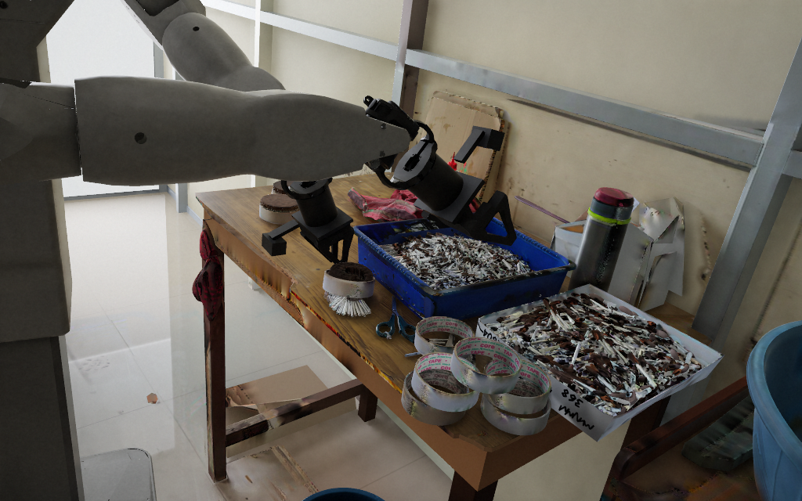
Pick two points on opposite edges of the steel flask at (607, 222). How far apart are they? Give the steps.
Physical size ≈ 16.7 cm
Endpoints: (591, 284), (616, 188)
Size in pixels = √((616 - 591)² + (284 - 188)²) = 99 px
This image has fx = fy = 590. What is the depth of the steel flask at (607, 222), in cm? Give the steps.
Distance = focal length × physical size / size in pixels = 590 × 16.7 / 99 = 99.5 cm
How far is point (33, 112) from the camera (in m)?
0.50
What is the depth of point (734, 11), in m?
0.93
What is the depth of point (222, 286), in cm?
128.2
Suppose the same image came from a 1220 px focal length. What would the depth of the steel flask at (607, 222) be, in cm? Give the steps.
Distance = focal length × physical size / size in pixels = 1220 × 16.7 / 99 = 205.8 cm
